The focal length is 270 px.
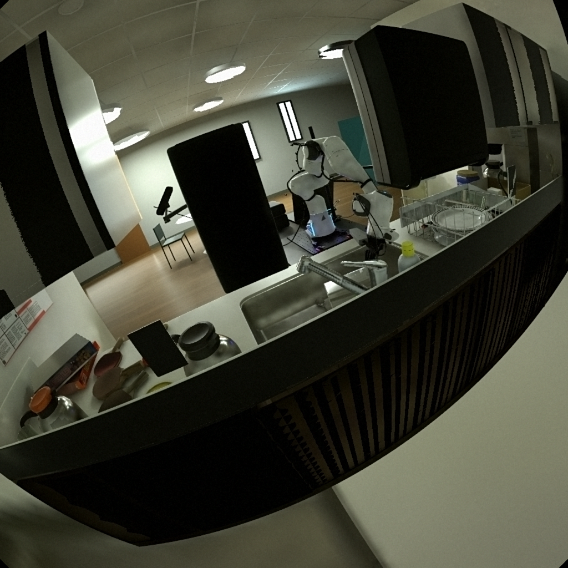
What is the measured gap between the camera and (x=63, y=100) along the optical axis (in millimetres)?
276

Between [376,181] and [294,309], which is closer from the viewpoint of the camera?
[376,181]

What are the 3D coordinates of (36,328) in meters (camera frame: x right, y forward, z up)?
(-1.386, 1.064, -0.250)

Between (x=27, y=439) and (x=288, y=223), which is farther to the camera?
(x=288, y=223)

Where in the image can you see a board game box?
(78, 351)

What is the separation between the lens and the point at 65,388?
821 mm

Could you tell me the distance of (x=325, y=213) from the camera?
5.178ft

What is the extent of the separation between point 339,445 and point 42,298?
180.0 cm

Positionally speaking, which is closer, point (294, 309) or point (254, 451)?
point (254, 451)

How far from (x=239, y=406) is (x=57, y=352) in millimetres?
1015

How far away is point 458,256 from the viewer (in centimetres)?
71.3

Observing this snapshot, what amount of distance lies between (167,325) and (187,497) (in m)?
0.717

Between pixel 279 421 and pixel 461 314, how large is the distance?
2.386 feet

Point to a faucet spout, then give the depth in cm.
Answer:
(338, 278), 77.8 cm

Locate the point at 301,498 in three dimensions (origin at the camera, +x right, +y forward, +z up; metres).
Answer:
(0.084, 1.028, -1.032)

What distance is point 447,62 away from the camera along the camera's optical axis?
0.461m

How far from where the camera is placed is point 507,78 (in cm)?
54.4

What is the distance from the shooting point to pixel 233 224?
0.463 m

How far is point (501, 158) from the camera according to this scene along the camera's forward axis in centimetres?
132.2
